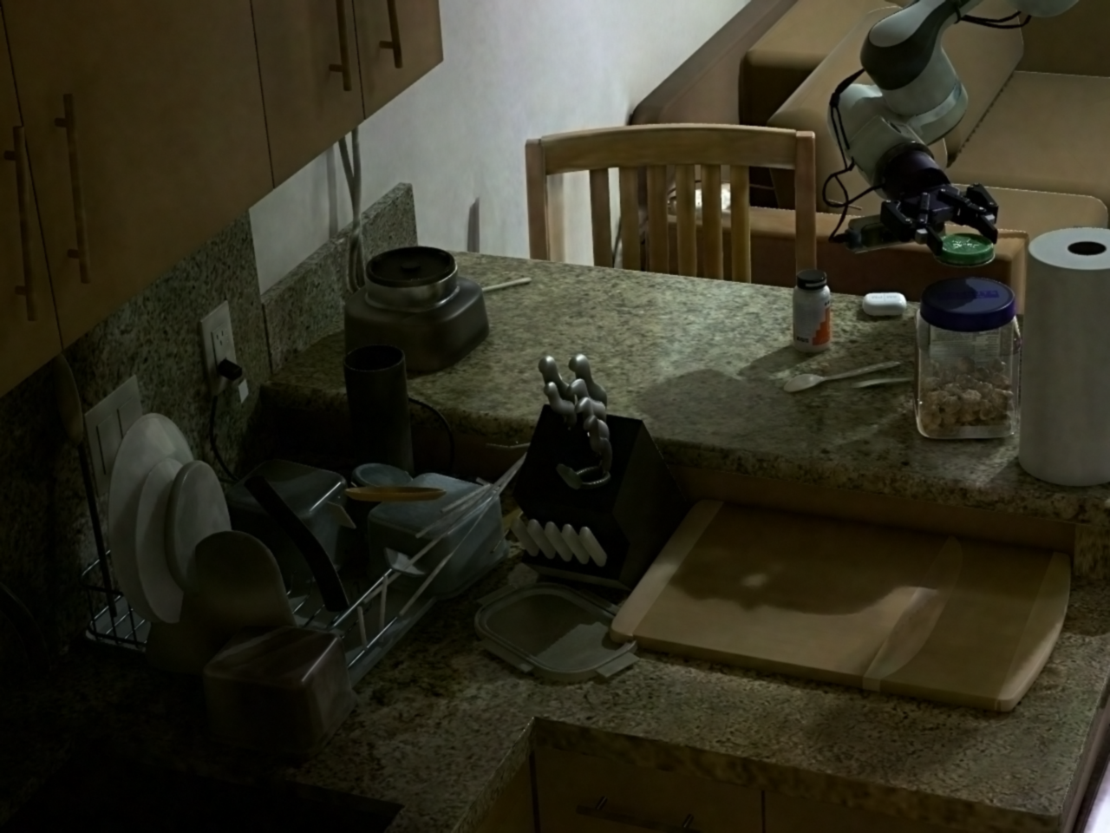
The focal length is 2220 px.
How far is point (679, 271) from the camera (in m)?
3.690
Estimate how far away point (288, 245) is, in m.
3.085
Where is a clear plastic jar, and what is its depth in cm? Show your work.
Location: (964, 393)
Edges: (914, 372), (1018, 374)
Size in pixels = √((1018 - 914)² + (374 - 372)²) = 104 px
Real size ≈ 12.9 cm
Distance from the camera = focal length × real size / size in pixels = 2220 × 12.9 / 104 = 275.4 cm
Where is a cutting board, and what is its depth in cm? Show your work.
Location: (989, 656)
Edges: (648, 568), (1058, 636)
Size in pixels = √((1058 - 648)² + (636 - 568)²) = 416 px
Real size ≈ 49.7 cm
Distance from the camera = focal length × real size / size in pixels = 2220 × 49.7 / 416 = 265.2 cm
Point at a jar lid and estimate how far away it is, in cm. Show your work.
Location: (963, 252)
Edges: (941, 250), (993, 250)
Size in pixels = 993 - 941 = 52 px
Real size ≈ 6.4 cm
Distance from the camera = focal length × real size / size in pixels = 2220 × 6.4 / 52 = 273.2 cm
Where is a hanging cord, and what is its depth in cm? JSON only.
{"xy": [357, 232], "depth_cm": 319.4}
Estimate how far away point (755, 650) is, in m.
2.541
